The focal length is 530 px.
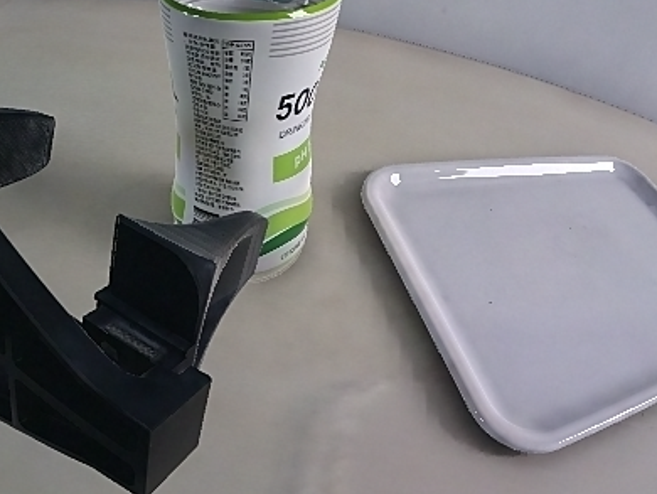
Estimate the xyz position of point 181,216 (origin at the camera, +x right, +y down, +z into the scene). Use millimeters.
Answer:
(-69, -15, 242)

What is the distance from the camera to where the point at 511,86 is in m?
0.475

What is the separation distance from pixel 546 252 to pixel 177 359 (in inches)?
10.54

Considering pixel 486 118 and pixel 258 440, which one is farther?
pixel 486 118

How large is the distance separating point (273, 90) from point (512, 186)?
22.0 cm

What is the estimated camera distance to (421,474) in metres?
0.204

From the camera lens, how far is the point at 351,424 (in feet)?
0.713

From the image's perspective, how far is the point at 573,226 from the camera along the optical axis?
330mm

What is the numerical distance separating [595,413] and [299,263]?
16.9 centimetres

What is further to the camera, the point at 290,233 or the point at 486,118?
the point at 486,118

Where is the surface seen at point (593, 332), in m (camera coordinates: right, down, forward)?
(0.148, 0.047, 0.267)

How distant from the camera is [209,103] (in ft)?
0.628

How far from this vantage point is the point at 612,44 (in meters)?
0.455

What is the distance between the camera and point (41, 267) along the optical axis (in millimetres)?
252

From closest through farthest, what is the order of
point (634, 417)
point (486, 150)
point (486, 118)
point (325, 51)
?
point (325, 51) → point (634, 417) → point (486, 150) → point (486, 118)

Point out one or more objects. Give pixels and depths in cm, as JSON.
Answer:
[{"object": "white tray", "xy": [544, 273], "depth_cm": 29.4}]

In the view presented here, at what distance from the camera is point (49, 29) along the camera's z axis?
44.9 cm

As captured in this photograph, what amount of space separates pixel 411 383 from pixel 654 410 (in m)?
0.141
